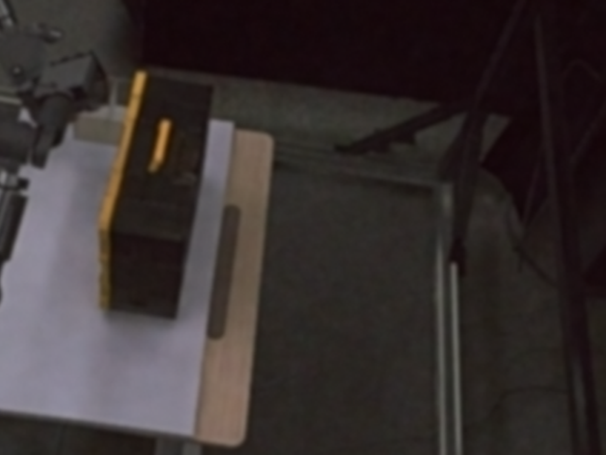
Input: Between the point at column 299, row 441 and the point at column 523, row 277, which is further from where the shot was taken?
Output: the point at column 523, row 277
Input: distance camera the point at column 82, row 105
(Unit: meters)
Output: 1.81 m
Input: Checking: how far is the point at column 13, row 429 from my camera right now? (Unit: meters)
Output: 2.57 m
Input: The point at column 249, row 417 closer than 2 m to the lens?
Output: no
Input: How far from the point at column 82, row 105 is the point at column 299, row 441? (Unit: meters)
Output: 1.27 m
